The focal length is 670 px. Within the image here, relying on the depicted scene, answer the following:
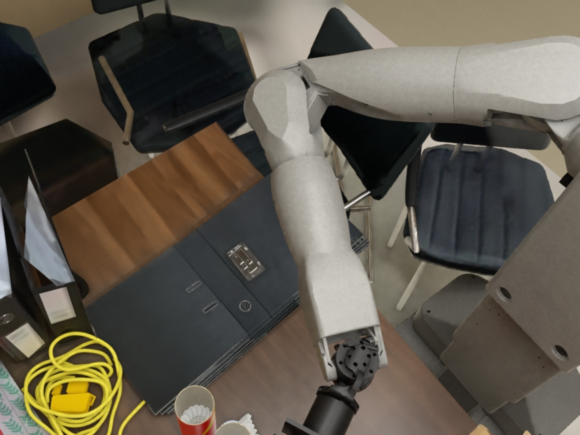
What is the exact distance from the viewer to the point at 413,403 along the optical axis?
1356mm

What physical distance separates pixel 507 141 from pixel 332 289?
1057 millimetres

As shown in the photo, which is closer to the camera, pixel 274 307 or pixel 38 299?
pixel 38 299

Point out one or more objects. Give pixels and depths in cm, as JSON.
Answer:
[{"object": "yellow cord", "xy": [68, 404], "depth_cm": 127.3}]

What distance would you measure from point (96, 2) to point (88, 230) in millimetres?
807

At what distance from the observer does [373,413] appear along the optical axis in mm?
1340

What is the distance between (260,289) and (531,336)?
0.576 metres

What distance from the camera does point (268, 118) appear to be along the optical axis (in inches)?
41.08

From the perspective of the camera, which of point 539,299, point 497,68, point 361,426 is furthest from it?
point 361,426

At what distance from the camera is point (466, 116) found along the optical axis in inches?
38.36

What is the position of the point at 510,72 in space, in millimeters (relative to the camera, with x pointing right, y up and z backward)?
(306, 201, -925)

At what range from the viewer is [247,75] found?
2.112m

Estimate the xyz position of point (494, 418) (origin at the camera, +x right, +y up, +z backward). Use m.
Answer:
(0.564, -0.556, -1.844)

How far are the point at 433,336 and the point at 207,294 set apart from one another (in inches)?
30.18

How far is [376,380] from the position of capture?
1.374m

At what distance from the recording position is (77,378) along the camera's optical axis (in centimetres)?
128.7

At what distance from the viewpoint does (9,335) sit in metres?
1.218

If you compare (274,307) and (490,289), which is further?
(274,307)
